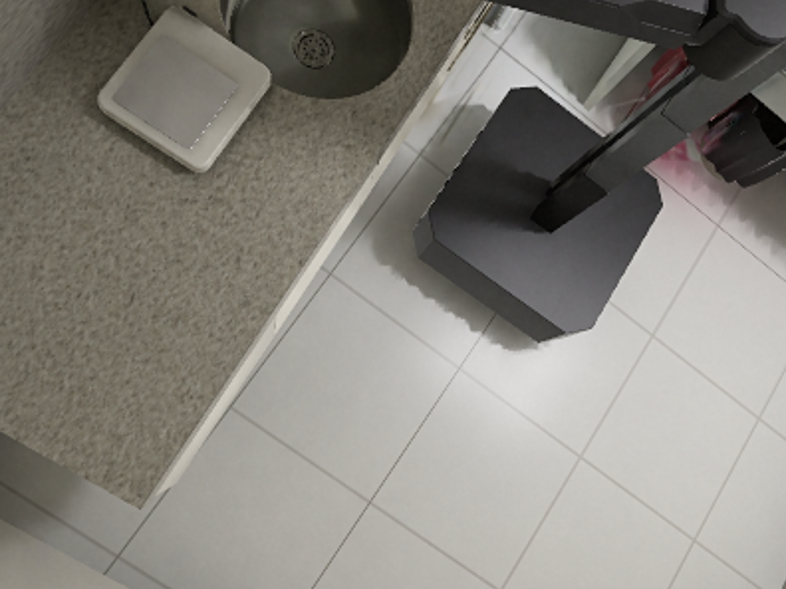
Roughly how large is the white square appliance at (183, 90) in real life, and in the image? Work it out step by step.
Actual size ≈ 22.5 cm
Endpoints: (146, 140), (223, 37)
Size in the image = √((223 − 146)² + (140 − 37)²) = 129 px
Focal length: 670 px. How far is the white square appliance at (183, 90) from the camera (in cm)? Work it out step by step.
Depth = focal length × actual size / size in the image = 670 × 22.5 / 129 = 116.9 cm
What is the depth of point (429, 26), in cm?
127.1
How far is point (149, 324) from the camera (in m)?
1.092
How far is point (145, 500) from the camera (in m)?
1.063
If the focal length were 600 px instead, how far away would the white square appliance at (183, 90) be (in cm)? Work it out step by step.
Depth = focal length × actual size / size in the image = 600 × 22.5 / 129 = 104.7 cm
